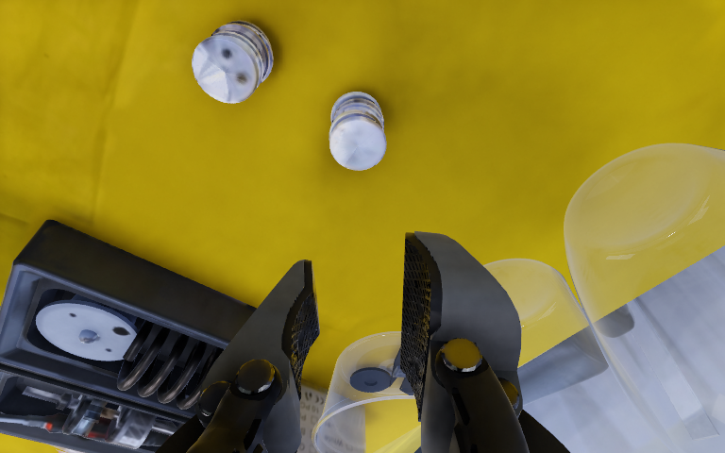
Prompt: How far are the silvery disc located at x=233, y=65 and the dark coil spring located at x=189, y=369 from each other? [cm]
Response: approximately 22.0 centimetres

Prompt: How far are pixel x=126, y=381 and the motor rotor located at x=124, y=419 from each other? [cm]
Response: approximately 10.9 centimetres

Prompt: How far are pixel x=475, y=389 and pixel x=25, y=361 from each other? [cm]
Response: approximately 35.2 centimetres

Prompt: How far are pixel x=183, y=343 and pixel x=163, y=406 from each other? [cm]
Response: approximately 8.5 centimetres

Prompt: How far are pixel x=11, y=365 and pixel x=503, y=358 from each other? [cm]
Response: approximately 35.6 centimetres

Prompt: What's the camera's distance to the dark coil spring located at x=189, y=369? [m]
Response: approximately 0.276 metres

